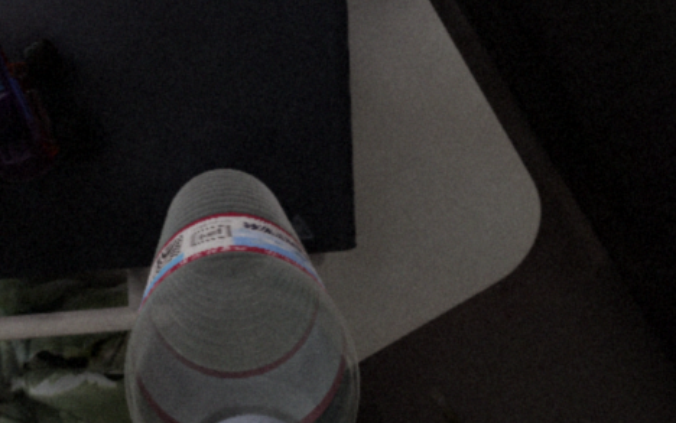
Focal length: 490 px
The spot at column 672, row 134 sits deeper in the scene than the spot at column 438, row 52, by 489 mm.
As the crow flies, the spot at column 438, row 52 to the spot at column 470, row 326 is 1165 mm.
The spot at column 470, row 326 is at a depth of 1537 mm.
Along the optical axis, the spot at column 587, row 42 lies beyond the spot at column 6, row 106 by 721 mm.
The depth at the spot at column 83, row 58 is 225 mm.
From the viewpoint of this photo, the spot at column 568, row 15 is 884 mm away.
